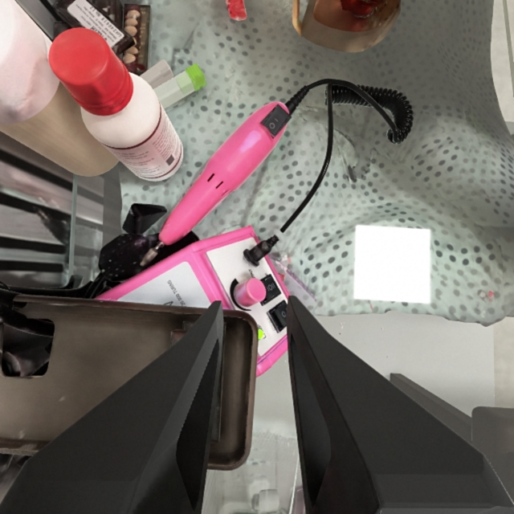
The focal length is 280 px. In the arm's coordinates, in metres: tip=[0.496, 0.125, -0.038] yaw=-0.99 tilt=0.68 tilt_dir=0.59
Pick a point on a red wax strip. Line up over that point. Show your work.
Red wax strip: pixel (235, 12)
Spot straight below the gripper: (255, 302)
Offset right in the picture ≈ -0.018 m
Offset up in the picture ≈ 0.233 m
Picture right, in the arm's axes = (cos(yaw), sin(yaw)) = (cos(-0.99), sin(-0.99)) = (0.549, -0.836)
Picture up, in the arm's axes = (-sin(yaw), cos(yaw)) = (0.836, 0.549)
Move = offset right × picture right + offset up × picture up = -0.018 × (0.549, -0.836) + 0.233 × (0.836, 0.549) = (0.185, 0.143) m
Target = tip + move = (0.496, 0.125) + (0.185, 0.143) = (0.681, 0.268) m
Length of the move = √(0.185² + 0.143²) = 0.234 m
Lined up before the move (within 0.02 m)? 0.234 ≥ 0.02, so no
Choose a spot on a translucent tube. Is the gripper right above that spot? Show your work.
Translucent tube: pixel (170, 95)
Spot straight below the gripper: (255, 302)
Offset right in the picture ≈ -0.068 m
Offset up in the picture ≈ 0.157 m
Picture right, in the arm's axes = (cos(yaw), sin(yaw)) = (cos(-0.99), sin(-0.99)) = (0.549, -0.836)
Picture up, in the arm's axes = (-sin(yaw), cos(yaw)) = (0.836, 0.549)
Move = offset right × picture right + offset up × picture up = -0.068 × (0.549, -0.836) + 0.157 × (0.836, 0.549) = (0.094, 0.143) m
Target = tip + move = (0.496, 0.125) + (0.094, 0.143) = (0.590, 0.268) m
Length of the move = √(0.094² + 0.143²) = 0.171 m
Lined up (within 0.02 m)? 0.171 ≥ 0.02, so no
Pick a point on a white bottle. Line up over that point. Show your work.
White bottle: pixel (163, 151)
Spot straight below the gripper: (255, 302)
Offset right in the picture ≈ -0.062 m
Offset up in the picture ≈ 0.098 m
Picture right, in the arm's axes = (cos(yaw), sin(yaw)) = (cos(-0.99), sin(-0.99)) = (0.549, -0.836)
Picture up, in the arm's axes = (-sin(yaw), cos(yaw)) = (0.836, 0.549)
Move = offset right × picture right + offset up × picture up = -0.062 × (0.549, -0.836) + 0.098 × (0.836, 0.549) = (0.048, 0.106) m
Target = tip + move = (0.496, 0.125) + (0.048, 0.106) = (0.544, 0.231) m
Length of the move = √(0.048² + 0.106²) = 0.116 m
Lined up before the move (within 0.02 m)? 0.116 ≥ 0.02, so no
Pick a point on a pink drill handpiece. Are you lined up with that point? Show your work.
Pink drill handpiece: pixel (233, 161)
Spot straight below the gripper: (255, 302)
Offset right in the picture ≈ -0.016 m
Offset up in the picture ≈ 0.094 m
Picture right, in the arm's axes = (cos(yaw), sin(yaw)) = (cos(-0.99), sin(-0.99)) = (0.549, -0.836)
Picture up, in the arm's axes = (-sin(yaw), cos(yaw)) = (0.836, 0.549)
Move = offset right × picture right + offset up × picture up = -0.016 × (0.549, -0.836) + 0.094 × (0.836, 0.549) = (0.070, 0.065) m
Target = tip + move = (0.496, 0.125) + (0.070, 0.065) = (0.566, 0.190) m
Length of the move = √(0.070² + 0.065²) = 0.096 m
Lined up (within 0.02 m)? 0.096 ≥ 0.02, so no
